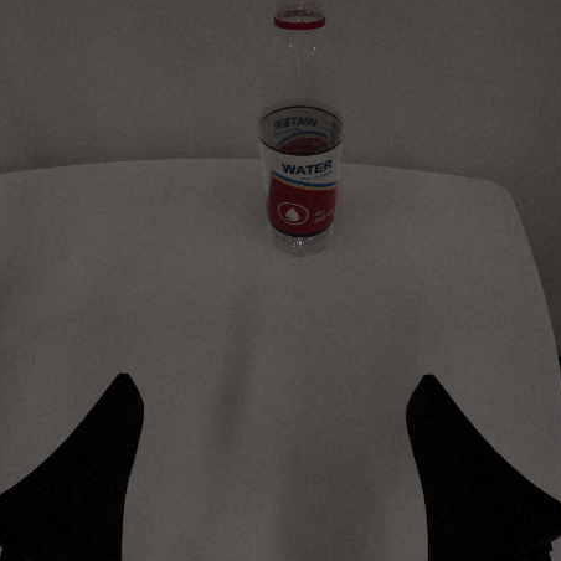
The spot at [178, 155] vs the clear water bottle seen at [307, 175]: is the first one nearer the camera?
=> No
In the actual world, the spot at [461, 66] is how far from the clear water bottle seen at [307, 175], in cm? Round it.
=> Approx. 22 centimetres
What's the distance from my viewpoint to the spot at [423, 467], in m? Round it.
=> Approx. 0.10 metres
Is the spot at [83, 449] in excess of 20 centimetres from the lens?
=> No
